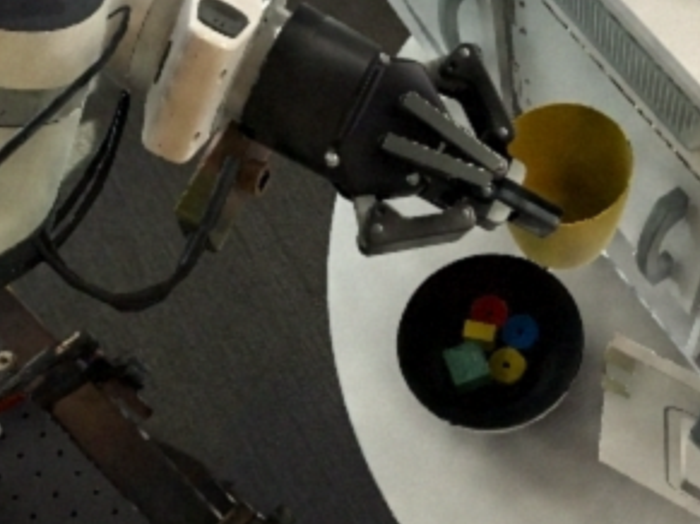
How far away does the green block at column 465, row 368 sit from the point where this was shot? Approximately 35.6 inches.
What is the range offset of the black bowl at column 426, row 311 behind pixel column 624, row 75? Approximately 13.3 inches.
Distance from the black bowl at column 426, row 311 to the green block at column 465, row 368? Approximately 2.8 inches.
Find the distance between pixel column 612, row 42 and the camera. Approximately 23.2 inches.
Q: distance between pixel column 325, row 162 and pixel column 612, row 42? Approximately 8.3 inches.
